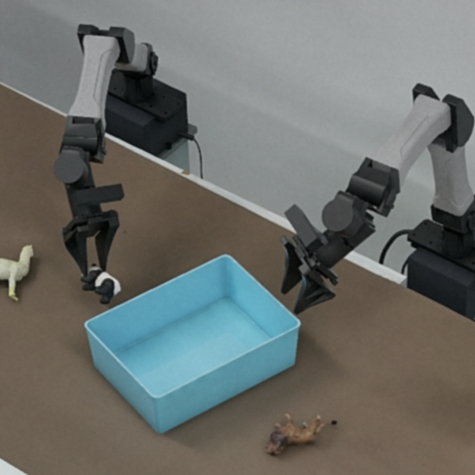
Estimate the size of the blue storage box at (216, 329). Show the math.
True size ≈ 34.1 cm
Edge pixels: (111, 384), (276, 298)
Size in the image = √((276 − 111)² + (384 − 298)²) = 186 px
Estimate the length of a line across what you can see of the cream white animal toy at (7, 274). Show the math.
True size ≈ 8.8 cm
Edge pixels: (2, 258), (16, 300)
Size in the image = √((16 − 2)² + (300 − 258)²) = 44 px
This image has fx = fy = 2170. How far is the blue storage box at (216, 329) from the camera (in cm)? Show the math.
Distance = focal length × true size ÷ size in the image = 2170 × 34.1 ÷ 186 = 397.8 cm
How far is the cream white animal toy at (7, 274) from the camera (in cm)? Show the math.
Distance = focal length × true size ÷ size in the image = 2170 × 8.8 ÷ 44 = 434.0 cm
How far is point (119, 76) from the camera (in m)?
4.632
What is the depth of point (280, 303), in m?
3.975
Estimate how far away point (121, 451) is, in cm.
385.3
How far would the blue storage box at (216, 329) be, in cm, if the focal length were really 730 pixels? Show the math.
Distance = focal length × true size ÷ size in the image = 730 × 34.1 ÷ 186 = 133.8 cm
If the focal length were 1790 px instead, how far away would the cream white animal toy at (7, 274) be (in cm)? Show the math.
Distance = focal length × true size ÷ size in the image = 1790 × 8.8 ÷ 44 = 358.0 cm
